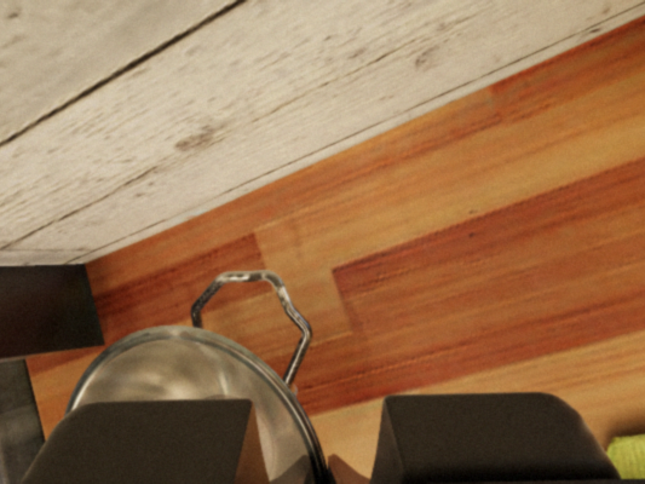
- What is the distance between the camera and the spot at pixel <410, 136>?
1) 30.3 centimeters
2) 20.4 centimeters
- 2
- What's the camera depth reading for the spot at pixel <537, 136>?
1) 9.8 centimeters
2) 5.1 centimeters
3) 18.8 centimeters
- 3
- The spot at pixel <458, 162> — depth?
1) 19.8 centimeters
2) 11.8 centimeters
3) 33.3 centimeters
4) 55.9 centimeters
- 1
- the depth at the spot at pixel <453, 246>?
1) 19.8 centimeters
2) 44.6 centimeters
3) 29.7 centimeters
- 1
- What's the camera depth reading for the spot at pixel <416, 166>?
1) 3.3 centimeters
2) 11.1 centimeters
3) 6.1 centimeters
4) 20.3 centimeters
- 4
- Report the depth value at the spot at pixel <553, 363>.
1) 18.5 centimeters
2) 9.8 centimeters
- 1
